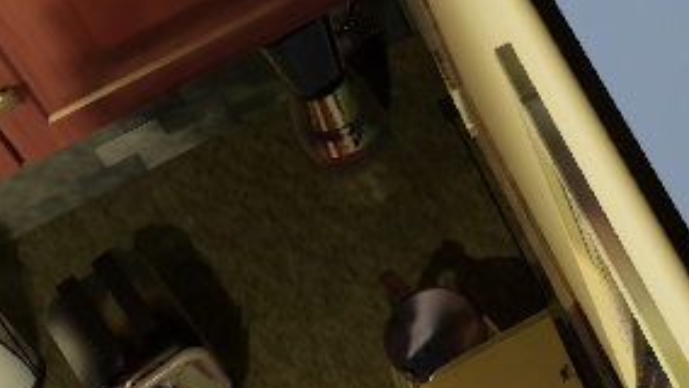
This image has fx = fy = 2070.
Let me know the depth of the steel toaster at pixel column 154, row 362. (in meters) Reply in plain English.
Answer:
The depth is 2.69 m.
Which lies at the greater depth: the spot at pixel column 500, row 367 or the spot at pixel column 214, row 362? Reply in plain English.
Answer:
The farther one is the spot at pixel column 214, row 362.
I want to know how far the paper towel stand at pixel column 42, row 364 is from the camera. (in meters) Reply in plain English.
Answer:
Depth: 2.94 m.
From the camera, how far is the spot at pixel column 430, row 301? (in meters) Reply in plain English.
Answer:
Roughly 2.59 m from the viewpoint.
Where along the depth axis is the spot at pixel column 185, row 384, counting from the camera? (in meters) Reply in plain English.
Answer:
The spot at pixel column 185, row 384 sits about 2.71 m away.
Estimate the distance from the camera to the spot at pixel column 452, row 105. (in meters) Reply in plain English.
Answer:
It's 2.75 m away.
